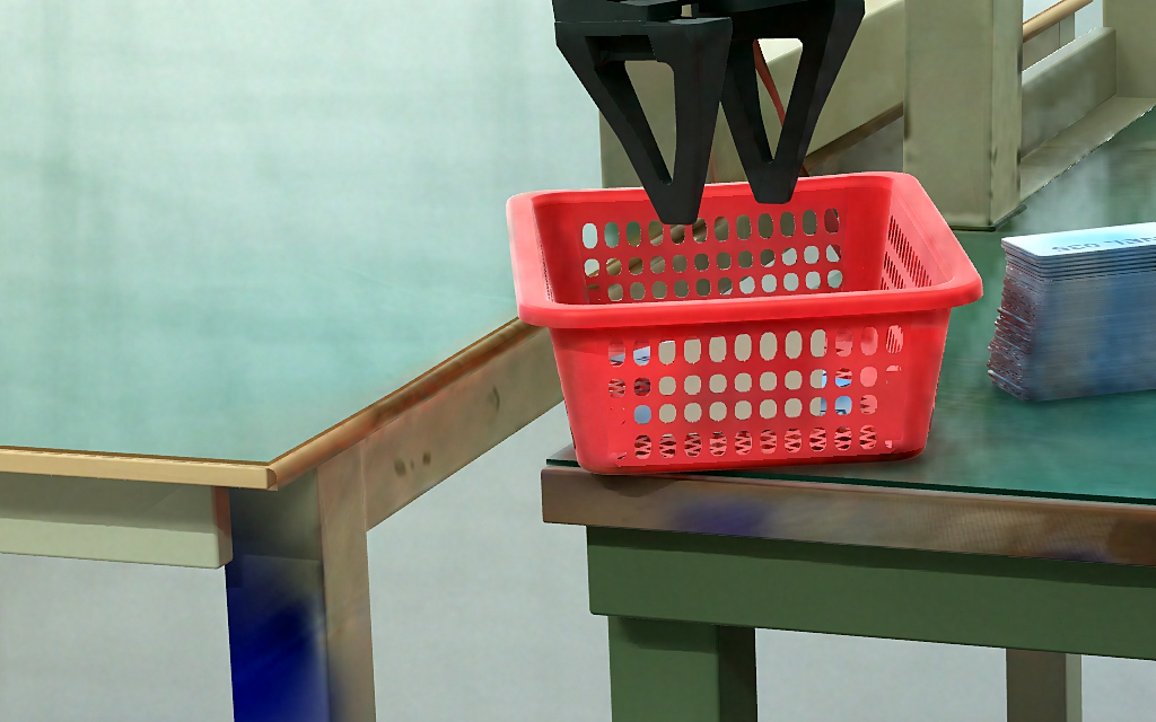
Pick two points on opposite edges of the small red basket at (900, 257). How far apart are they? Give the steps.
Physical size ≈ 13.4 cm
Edges: (550, 335), (950, 312)
Apparent size = √((950 - 550)² + (335 - 312)²) = 401 px
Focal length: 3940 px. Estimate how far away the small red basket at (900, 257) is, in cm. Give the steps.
Distance = focal length × physical size / apparent size = 3940 × 13.4 / 401 = 131.7 cm
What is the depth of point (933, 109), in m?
1.709
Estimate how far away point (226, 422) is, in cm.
144.6
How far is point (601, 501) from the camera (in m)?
1.350
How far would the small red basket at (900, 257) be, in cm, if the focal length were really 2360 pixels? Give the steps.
Distance = focal length × physical size / apparent size = 2360 × 13.4 / 401 = 78.9 cm
